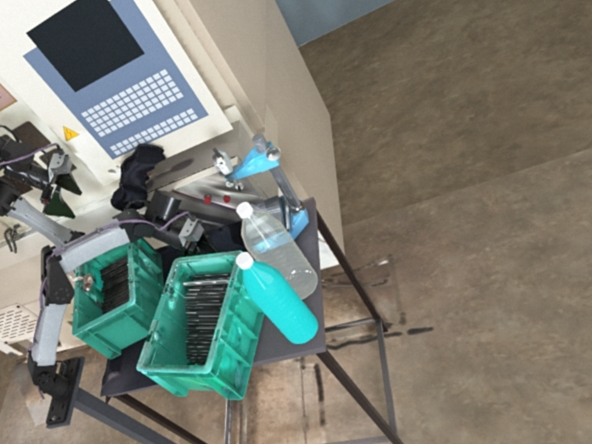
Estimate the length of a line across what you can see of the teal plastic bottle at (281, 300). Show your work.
Physical size ≈ 7.7 cm
Edges: (265, 313), (294, 290)
Size in pixels = √((294 − 265)² + (313 − 290)²) = 37 px
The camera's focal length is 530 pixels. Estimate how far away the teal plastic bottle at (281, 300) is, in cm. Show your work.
Depth = focal length × physical size ÷ size in pixels = 530 × 7.7 ÷ 37 = 110.3 cm
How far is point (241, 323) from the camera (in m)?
1.207
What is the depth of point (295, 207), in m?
1.357
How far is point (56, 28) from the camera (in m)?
1.204
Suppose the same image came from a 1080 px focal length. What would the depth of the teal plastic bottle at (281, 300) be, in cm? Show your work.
Depth = focal length × physical size ÷ size in pixels = 1080 × 7.7 ÷ 37 = 224.8 cm
